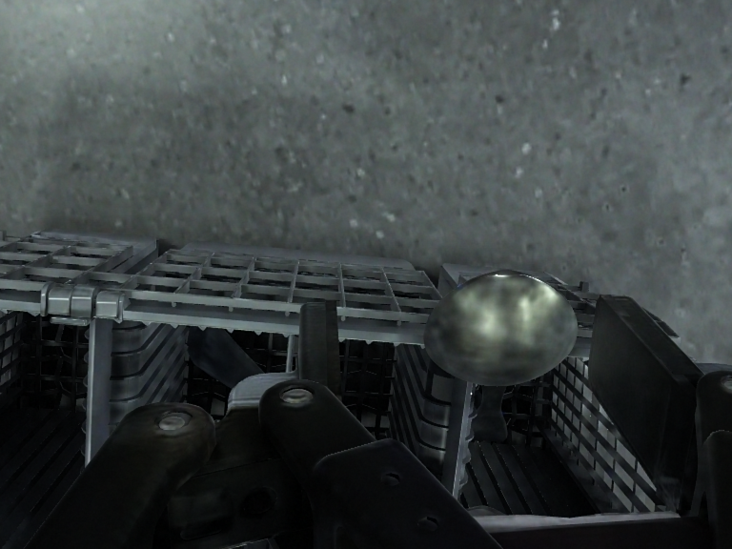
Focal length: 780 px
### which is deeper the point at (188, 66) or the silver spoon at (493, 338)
the point at (188, 66)

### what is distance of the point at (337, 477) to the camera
95 mm

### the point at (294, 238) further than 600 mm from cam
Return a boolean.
false

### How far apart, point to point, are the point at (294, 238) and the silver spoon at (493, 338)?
153 mm

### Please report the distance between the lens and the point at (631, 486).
339 mm

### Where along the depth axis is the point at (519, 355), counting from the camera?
176 mm

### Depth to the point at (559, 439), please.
307 mm

